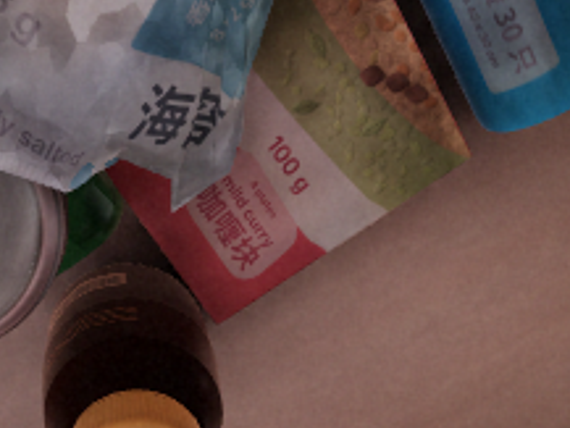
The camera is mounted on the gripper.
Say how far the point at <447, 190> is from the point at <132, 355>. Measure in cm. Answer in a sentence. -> The 3D distance between the point at <447, 190> and the point at <132, 355> comes to 14.2 centimetres.
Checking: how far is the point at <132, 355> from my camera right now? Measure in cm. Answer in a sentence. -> In this image, the depth of the point at <132, 355> is roughly 21.6 centimetres.
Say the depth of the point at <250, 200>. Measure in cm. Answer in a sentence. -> From the viewpoint of this photo, the point at <250, 200> is 25.7 centimetres away.
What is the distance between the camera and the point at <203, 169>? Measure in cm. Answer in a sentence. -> In camera coordinates, the point at <203, 169> has a depth of 23.2 centimetres.
